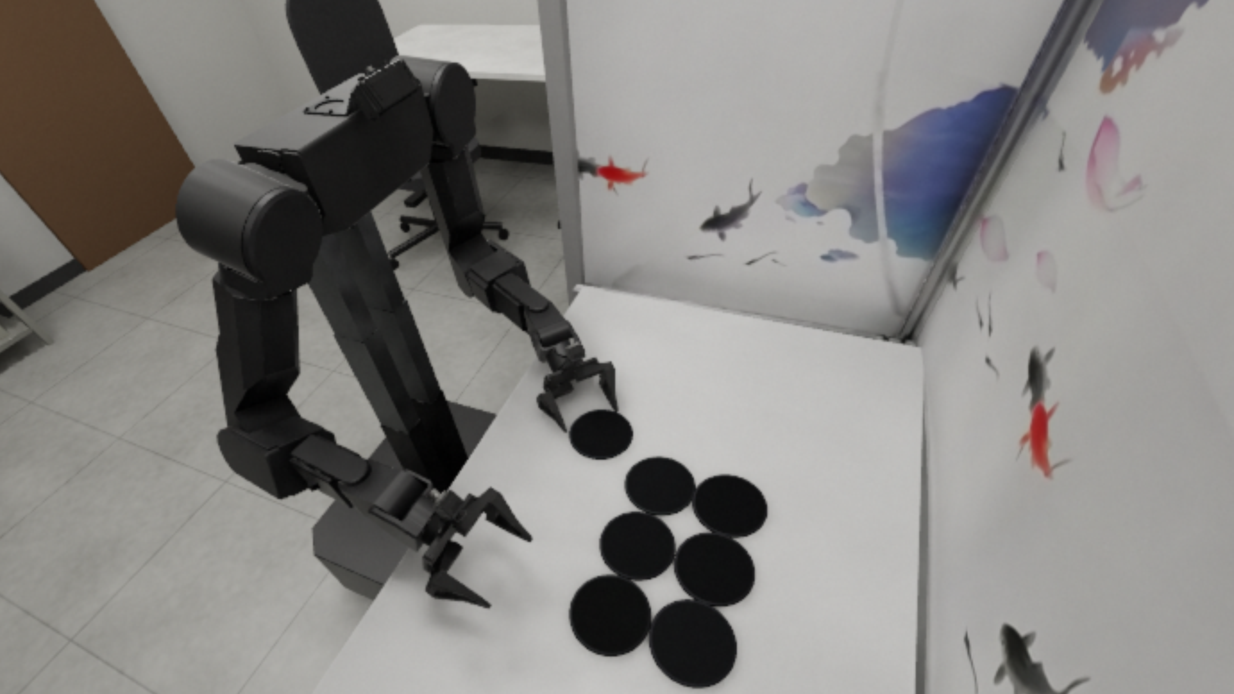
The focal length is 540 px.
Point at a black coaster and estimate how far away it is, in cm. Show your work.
Pixel: (589, 426)
Edges: (568, 434), (632, 434)
Apparent span = 632 - 568 = 64 px
True span ≈ 11.2 cm
Distance = focal length · true span / apparent span = 540 · 11.2 / 64 = 94.5 cm
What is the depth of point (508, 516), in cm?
71.0
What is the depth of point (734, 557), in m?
0.772
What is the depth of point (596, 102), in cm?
101.3
